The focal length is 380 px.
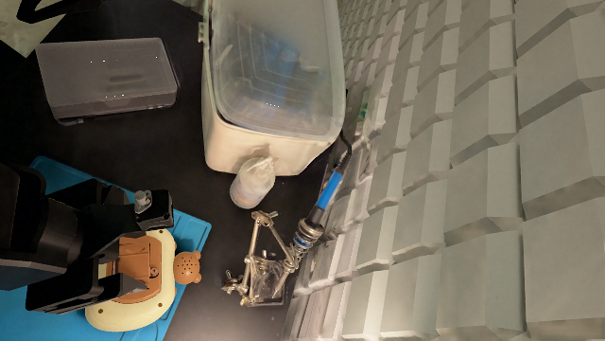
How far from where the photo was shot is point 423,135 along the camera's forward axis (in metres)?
0.450

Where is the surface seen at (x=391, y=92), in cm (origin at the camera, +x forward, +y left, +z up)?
(61.5, -14.5, 12.7)

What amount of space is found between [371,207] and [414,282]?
0.169 meters

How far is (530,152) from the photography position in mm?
280

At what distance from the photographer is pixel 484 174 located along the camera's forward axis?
1.043 ft

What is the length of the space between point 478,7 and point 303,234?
345 millimetres

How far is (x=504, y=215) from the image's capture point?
0.950 feet

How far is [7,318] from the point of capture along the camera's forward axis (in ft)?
1.297

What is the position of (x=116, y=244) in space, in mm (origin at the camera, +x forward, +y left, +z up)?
(335, 164, -66)

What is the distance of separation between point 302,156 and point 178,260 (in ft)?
0.661

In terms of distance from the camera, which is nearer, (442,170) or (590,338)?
(590,338)

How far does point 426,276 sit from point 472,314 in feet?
0.248

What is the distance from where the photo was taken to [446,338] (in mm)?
297

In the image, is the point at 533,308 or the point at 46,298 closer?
the point at 533,308

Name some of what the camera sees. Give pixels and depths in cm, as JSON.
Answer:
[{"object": "clear plastic storage box", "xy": [126, 78], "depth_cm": 50.9}, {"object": "blue soldering iron", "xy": [340, 174], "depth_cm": 45.3}, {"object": "translucent white bottle", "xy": [246, 182], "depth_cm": 47.7}]

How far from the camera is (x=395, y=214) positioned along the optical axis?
45.4 centimetres

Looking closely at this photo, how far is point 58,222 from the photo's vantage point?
0.922 ft

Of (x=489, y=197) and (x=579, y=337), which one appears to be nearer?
(x=579, y=337)
